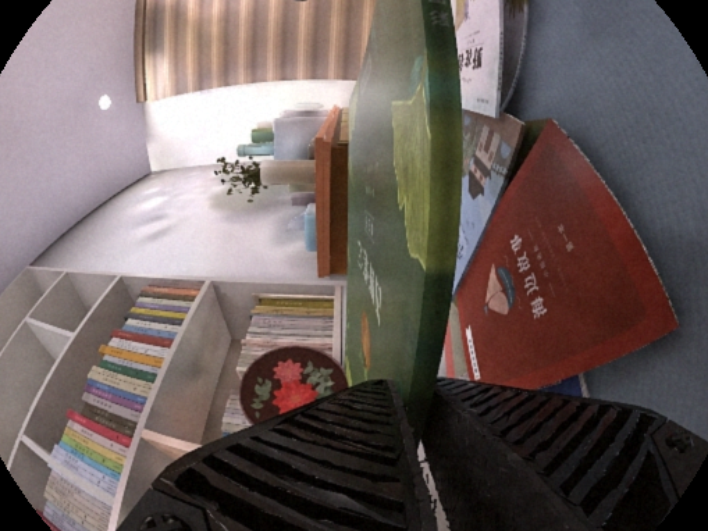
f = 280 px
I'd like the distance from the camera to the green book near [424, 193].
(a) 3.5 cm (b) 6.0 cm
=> (a)
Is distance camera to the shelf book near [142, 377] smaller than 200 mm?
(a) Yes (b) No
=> (b)
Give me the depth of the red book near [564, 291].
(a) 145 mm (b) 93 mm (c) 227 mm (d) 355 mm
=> (a)
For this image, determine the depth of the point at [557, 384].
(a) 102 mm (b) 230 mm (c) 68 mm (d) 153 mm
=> (d)
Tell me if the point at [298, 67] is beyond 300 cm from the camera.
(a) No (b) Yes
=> (a)
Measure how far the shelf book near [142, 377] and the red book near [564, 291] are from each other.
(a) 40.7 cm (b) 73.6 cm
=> (b)
